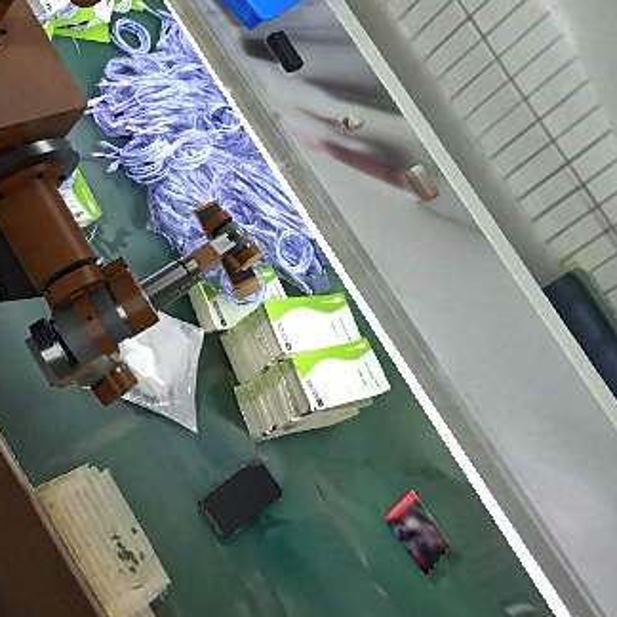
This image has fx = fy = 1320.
**How far do you reckon the spot at (54,185) is from the black phone at (250,478) in m?**
0.84m

**Depth estimate for the spot at (115,494), please. Use m.**
2.10m

**Give the 3D distance separating the spot at (324,370) and the spot at (288,275). Use m.**
0.29m

**Range to the black phone at (250,478) in m?**
2.25m

**Checking: how far is the spot at (324,370) from my camera right now in m?**
2.25m

**How far from the camera would you say the spot at (181,189) is in m?**
2.39m

